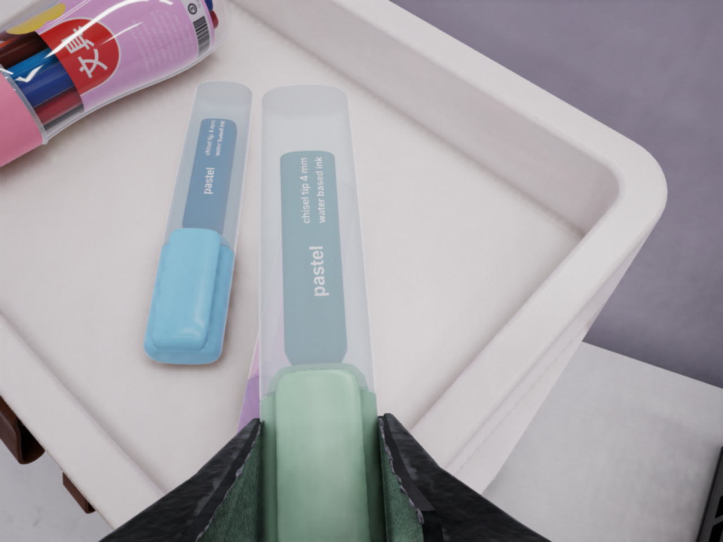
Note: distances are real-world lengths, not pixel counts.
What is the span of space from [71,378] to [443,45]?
17.8cm

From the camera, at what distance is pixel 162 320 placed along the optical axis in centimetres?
20.1

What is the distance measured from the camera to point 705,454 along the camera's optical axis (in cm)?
45.3

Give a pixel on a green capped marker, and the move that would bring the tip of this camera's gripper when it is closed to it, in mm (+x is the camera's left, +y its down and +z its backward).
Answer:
(299, 156), offset (6, -56, -22)

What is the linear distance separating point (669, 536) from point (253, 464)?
0.395 meters

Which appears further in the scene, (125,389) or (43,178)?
(43,178)

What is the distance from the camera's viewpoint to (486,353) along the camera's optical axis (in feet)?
0.634

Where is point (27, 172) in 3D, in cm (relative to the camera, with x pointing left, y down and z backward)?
(13.2, -3.9, -25.9)

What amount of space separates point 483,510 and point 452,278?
153 mm

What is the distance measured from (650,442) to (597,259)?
1.013 ft

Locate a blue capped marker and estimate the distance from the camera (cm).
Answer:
(211,135), 24.8 cm

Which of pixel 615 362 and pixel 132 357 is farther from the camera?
pixel 615 362

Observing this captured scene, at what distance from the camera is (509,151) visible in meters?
0.249

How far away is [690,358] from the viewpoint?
0.501 metres

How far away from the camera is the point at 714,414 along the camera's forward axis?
47.0 cm

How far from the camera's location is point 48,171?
0.851 ft

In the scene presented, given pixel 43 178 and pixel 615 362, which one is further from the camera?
pixel 615 362

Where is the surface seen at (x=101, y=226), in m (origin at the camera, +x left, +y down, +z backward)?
(0.097, -0.017, -0.245)

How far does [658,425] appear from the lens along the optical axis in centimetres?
46.4
